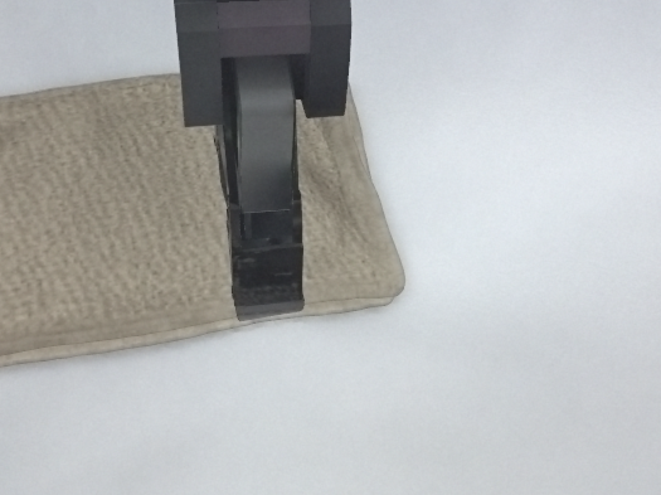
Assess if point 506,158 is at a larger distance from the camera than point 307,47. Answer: yes
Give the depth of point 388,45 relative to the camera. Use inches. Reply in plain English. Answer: Estimated at 21.2 inches.
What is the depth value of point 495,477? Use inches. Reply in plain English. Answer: About 16.8 inches.
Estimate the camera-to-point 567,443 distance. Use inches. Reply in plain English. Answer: I'd say 17.2 inches.
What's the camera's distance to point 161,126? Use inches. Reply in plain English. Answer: Approximately 19.4 inches.
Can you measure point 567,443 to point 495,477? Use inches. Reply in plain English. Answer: 1.7 inches
